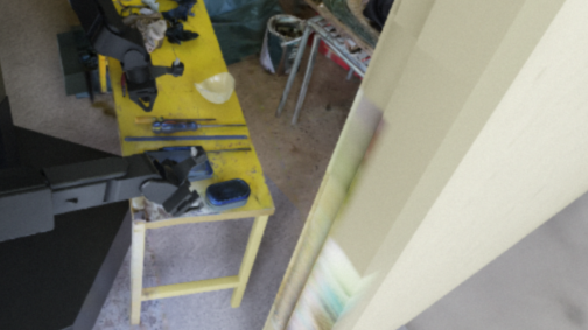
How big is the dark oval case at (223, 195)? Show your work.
True size ≈ 10.9 cm
Endpoints: (204, 199), (250, 190)
Apparent size = √((250 - 204)² + (199 - 190)²) = 47 px
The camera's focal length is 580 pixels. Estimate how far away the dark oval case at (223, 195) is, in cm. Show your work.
Distance from the camera = focal length · true size / apparent size = 580 · 10.9 / 47 = 134.5 cm
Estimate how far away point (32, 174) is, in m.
0.96
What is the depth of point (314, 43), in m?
2.02
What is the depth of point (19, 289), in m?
1.38
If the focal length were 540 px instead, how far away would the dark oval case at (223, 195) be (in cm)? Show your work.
Distance from the camera = focal length · true size / apparent size = 540 · 10.9 / 47 = 125.2 cm
